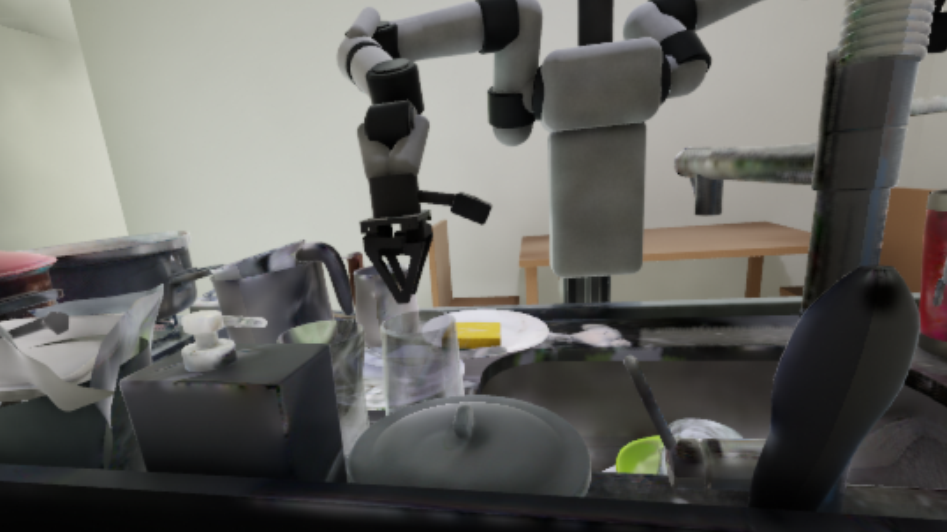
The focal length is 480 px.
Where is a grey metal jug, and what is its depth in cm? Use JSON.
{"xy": [287, 252], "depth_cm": 64.4}
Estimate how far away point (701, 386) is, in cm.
63.6
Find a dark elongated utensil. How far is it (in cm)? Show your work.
Position in the image: (873, 353)
Endpoints: (778, 365), (881, 416)
Apparent size = √((881 − 778)² + (416 − 365)²) = 115 px
Physical size ≈ 3.9 cm
Distance from the camera = focal length × physical size ÷ apparent size = 480 × 3.9 ÷ 115 = 16.3 cm
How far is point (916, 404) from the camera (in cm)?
51.1
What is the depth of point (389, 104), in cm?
54.8
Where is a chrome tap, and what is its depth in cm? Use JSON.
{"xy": [845, 138], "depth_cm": 23.5}
